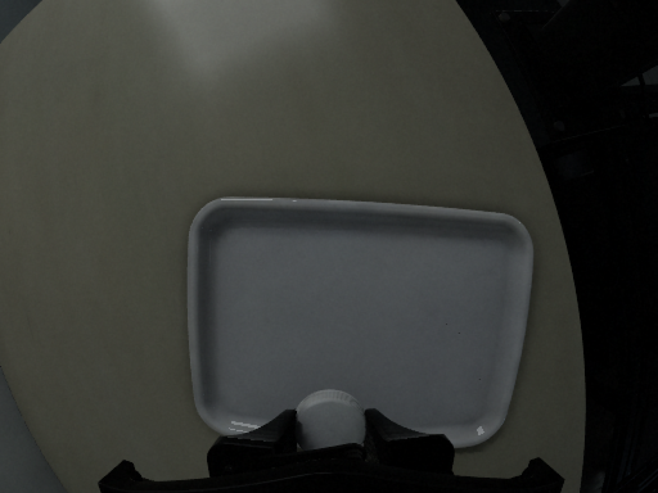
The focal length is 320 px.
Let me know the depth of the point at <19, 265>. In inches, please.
about 9.6 inches
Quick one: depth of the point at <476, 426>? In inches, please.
about 8.6 inches
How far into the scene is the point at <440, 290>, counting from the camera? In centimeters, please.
about 21.9 centimeters
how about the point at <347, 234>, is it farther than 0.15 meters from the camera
yep
